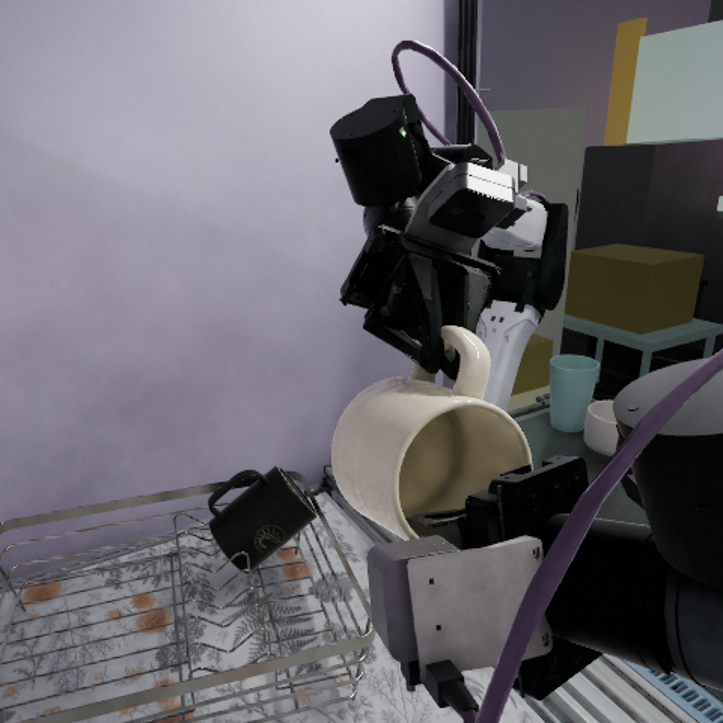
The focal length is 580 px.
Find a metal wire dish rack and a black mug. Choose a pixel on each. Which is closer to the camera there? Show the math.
Metal wire dish rack: at (273, 663), depth: about 50.8 cm
Black mug: at (240, 526), depth: about 69.6 cm
Compare the depths: 50.8 < 69.6
Answer: metal wire dish rack
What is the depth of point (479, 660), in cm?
24.5
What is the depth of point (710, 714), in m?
0.552
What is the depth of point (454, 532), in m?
0.295
